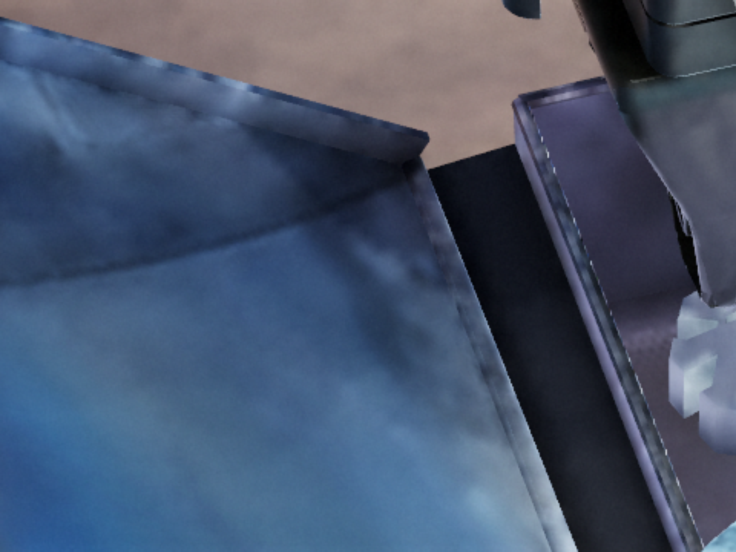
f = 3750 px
The picture puts the spot at (x=578, y=220) at a depth of 59.5 cm.
Measured in 3D, the distance from the spot at (x=117, y=98) to the silver toothed disc at (x=699, y=381) is 10.6 cm.
Measured in 3D, the distance from the spot at (x=591, y=336) to the spot at (x=689, y=129) is 5.8 cm.
In camera coordinates, the silver toothed disc at (x=699, y=381) has a depth of 58.9 cm.
As for the spot at (x=626, y=224) and the spot at (x=351, y=109), the farther away is the spot at (x=351, y=109).
Of the spot at (x=144, y=37) and the spot at (x=591, y=336), nearest the camera position is the spot at (x=591, y=336).
The spot at (x=689, y=129) lies at roughly 50.4 cm from the camera.
The vector from the spot at (x=626, y=224) to the spot at (x=351, y=109) has a length of 17.7 cm.
